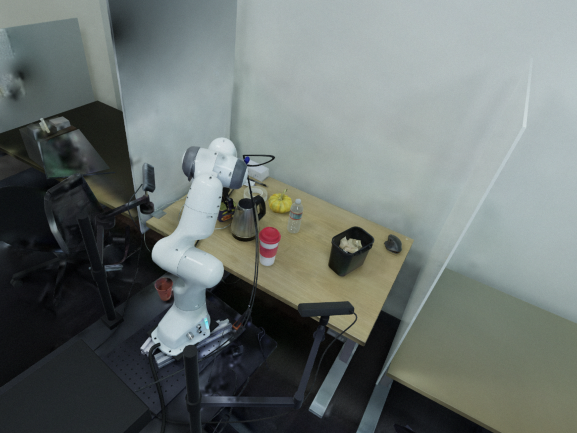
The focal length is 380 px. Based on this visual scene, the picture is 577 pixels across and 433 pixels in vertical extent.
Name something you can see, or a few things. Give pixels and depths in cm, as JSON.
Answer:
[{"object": "clear water bottle", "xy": [293, 225], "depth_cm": 187.8}, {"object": "black trash bin", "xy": [342, 263], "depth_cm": 166.8}, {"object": "yellow fruit", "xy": [275, 202], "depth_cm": 199.3}]

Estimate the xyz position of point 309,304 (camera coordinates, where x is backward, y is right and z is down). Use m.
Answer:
(-1.171, 0.065, 0.273)

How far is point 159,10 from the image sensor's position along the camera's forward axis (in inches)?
57.13

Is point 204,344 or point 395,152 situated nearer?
point 204,344

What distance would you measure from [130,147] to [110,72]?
4.626ft

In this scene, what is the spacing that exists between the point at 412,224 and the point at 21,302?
2.404 meters

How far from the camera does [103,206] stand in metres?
3.064

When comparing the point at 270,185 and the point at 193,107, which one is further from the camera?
the point at 270,185

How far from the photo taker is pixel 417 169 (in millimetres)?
1893

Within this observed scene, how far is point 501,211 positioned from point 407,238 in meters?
0.457

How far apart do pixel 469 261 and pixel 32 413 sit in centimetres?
197.6

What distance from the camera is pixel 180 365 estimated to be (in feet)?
4.519

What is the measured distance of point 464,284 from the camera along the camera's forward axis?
6.240 feet

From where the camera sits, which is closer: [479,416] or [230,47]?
[479,416]

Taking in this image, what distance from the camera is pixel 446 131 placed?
1729mm

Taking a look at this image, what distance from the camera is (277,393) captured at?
2.109 metres

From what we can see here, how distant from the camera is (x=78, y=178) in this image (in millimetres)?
1589

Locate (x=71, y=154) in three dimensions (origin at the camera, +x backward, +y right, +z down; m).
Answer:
(-2.046, -1.174, -0.334)
